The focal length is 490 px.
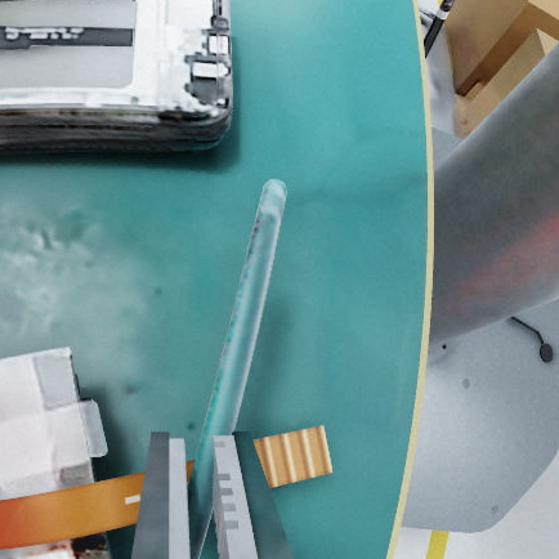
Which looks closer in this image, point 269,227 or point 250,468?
point 250,468

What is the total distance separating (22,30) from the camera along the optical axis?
0.146m

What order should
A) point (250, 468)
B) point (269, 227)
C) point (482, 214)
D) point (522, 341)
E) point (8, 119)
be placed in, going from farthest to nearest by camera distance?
point (522, 341), point (482, 214), point (8, 119), point (269, 227), point (250, 468)

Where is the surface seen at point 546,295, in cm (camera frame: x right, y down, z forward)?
(21.9, 0.7, 36.3)

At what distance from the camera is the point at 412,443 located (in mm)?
161

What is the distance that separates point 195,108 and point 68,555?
13.4 centimetres

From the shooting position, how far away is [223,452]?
8.6 cm

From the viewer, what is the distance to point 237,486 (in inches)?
3.01

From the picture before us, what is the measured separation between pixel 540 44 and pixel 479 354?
0.741 metres

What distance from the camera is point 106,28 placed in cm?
15.5

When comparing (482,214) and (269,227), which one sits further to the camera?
(482,214)

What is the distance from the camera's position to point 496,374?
62.7 cm

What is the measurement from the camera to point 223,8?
16.8 centimetres

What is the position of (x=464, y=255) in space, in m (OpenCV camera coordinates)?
(0.151, -0.022, 0.384)

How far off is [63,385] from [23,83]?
10.4 cm

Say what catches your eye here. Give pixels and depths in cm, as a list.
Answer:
- phone screen (80, 47): 15.1 cm

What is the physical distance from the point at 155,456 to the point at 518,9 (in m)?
1.323

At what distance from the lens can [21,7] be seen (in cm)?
15.2
